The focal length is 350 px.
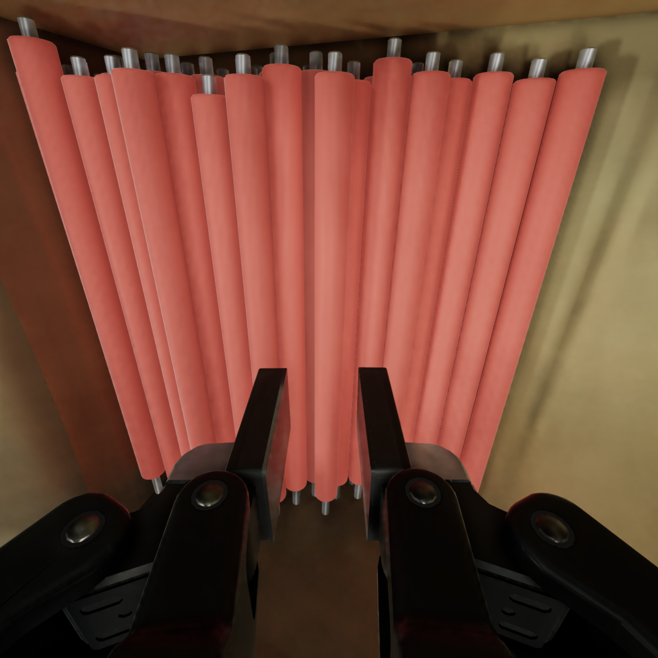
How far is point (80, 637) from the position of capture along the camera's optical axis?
0.058 metres

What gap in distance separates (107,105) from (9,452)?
174 millimetres

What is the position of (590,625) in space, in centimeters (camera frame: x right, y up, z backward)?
(4.1, -4.6, -5.5)

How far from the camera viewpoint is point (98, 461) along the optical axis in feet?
0.686

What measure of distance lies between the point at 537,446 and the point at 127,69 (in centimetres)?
25.6

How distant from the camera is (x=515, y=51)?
0.443 feet

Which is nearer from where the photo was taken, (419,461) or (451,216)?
(419,461)

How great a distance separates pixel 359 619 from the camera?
0.194m

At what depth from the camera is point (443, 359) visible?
184 mm

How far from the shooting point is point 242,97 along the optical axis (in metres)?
0.124

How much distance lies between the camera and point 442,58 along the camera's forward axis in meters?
0.144

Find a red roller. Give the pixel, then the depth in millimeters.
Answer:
(144, 85), 123 millimeters

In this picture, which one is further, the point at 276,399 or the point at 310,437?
the point at 310,437

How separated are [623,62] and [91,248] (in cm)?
22.3

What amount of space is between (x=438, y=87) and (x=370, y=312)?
9.3 centimetres

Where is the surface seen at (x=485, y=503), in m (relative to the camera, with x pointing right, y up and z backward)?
(0.028, -0.031, -0.063)

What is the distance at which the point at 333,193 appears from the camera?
0.139 metres

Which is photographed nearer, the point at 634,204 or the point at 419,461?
the point at 419,461

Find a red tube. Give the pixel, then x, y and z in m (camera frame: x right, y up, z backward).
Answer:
(331, 348), at (0.001, -0.010, -0.171)
